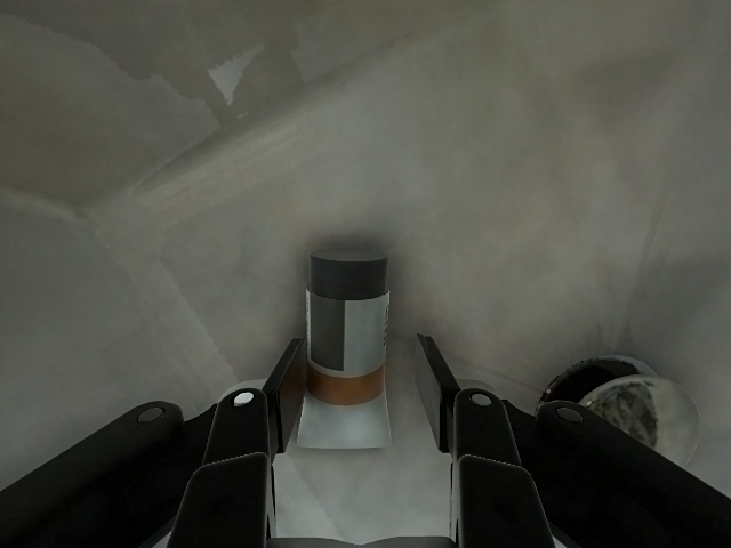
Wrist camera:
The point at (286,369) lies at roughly 85 millimeters from the camera.
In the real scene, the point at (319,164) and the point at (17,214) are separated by 100 millimeters, point to point.
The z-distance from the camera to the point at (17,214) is 88 millimeters.
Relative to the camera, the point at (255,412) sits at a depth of 62 millimeters.
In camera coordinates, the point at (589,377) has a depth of 133 millimeters.
